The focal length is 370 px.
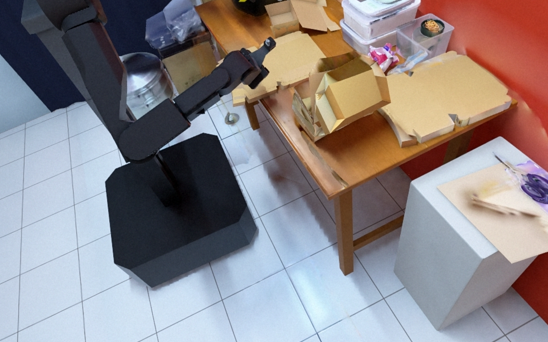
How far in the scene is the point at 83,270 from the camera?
6.046 ft

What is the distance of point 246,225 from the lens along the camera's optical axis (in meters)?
1.64

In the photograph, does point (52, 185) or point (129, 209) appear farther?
point (52, 185)

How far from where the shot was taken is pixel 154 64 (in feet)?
7.87

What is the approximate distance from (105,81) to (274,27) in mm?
735

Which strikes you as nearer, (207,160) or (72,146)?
(207,160)

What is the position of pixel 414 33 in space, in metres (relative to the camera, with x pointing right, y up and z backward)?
(0.442, 0.432, -1.158)

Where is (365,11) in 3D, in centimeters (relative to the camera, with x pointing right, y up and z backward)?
(28.7, 49.8, -114.9)

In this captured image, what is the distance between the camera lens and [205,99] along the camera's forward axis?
0.91m

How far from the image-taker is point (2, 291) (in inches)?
72.87

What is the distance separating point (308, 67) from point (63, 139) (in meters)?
2.00

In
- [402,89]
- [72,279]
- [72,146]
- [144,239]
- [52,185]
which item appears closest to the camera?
[402,89]

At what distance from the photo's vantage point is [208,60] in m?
2.39

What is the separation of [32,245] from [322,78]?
193.5cm

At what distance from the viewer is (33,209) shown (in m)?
2.16

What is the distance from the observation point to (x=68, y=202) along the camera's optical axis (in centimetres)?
214.4

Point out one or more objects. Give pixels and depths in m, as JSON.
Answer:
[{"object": "brown cardboard box", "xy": [310, 8], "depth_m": 1.467}, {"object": "clear plastic bag", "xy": [413, 57], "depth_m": 1.112}]

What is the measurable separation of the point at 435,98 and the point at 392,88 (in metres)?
0.12
